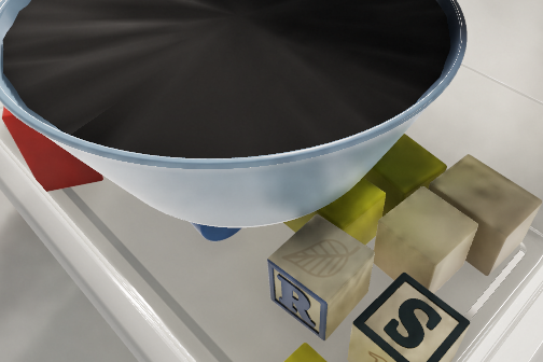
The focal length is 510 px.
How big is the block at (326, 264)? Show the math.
True size ~ 4.2 cm
Endpoints: (287, 313), (350, 235)
Apparent size = sqrt((350 - 287)**2 + (313 - 235)**2) = 100 px
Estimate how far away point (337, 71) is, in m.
0.174
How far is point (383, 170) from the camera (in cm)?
22.9
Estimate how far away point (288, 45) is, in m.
0.186
